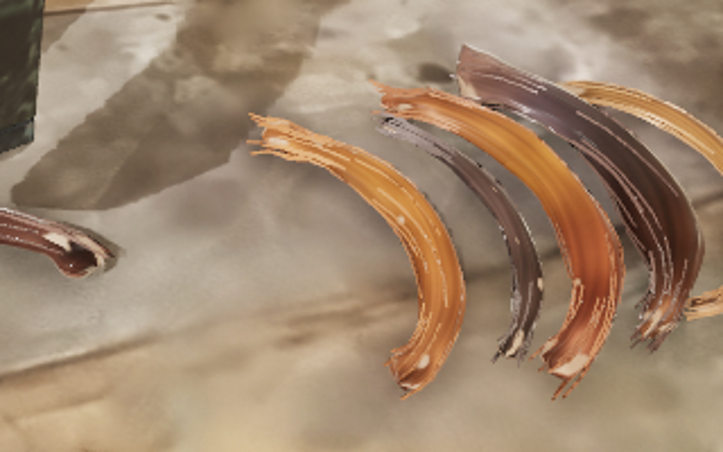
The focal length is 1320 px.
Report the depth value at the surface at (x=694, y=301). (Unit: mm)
Its depth is about 340 mm.

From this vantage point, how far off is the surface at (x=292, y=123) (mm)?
Estimated at 342 mm.

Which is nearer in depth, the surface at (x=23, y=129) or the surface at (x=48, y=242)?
The surface at (x=23, y=129) is closer to the camera.

